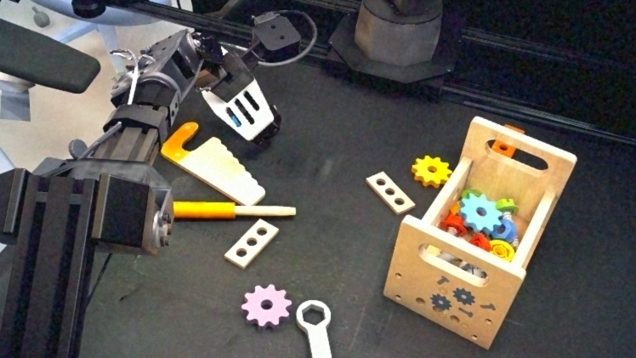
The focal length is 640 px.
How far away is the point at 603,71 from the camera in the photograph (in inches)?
42.34

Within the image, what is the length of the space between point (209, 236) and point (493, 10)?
0.659m

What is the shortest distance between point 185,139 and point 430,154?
344mm

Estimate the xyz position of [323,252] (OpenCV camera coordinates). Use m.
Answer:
(0.007, 0.089, 0.767)

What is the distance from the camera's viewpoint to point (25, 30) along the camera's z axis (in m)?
1.134

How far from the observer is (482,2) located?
1113mm

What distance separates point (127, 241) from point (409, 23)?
2.177 feet

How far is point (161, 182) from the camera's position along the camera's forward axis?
1.535 feet

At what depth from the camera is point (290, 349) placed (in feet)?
2.211

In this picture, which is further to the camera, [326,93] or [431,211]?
[326,93]

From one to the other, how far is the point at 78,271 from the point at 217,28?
30.78 inches

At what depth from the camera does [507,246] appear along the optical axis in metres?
0.760

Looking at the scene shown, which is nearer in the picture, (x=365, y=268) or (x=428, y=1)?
(x=365, y=268)

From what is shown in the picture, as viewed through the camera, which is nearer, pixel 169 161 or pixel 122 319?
pixel 122 319

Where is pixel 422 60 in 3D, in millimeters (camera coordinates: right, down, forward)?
(162, -184, 996)

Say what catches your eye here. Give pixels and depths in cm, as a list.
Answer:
- toolbox [417,282]: 68.3 cm
- toy saw [214,167]: 84.8 cm
- lilac gear [266,315]: 69.0 cm
- orange screwdriver [230,210]: 78.2 cm
- short strip [229,255]: 74.8 cm
- blue gear [482,224]: 75.4 cm

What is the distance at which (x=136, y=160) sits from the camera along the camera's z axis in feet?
1.631

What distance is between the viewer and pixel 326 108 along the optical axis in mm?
963
